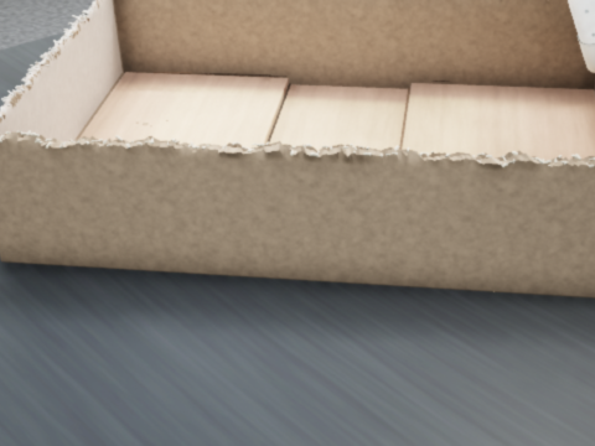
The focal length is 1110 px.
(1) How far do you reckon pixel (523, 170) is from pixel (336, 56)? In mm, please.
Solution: 182mm
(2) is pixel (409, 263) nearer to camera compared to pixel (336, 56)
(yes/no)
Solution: yes
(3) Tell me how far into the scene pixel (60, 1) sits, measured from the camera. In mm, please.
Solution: 2064mm
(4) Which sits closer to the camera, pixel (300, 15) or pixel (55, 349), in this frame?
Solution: pixel (55, 349)
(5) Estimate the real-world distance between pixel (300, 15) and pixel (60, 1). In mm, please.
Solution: 1652mm
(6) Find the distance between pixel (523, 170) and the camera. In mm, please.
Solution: 350mm
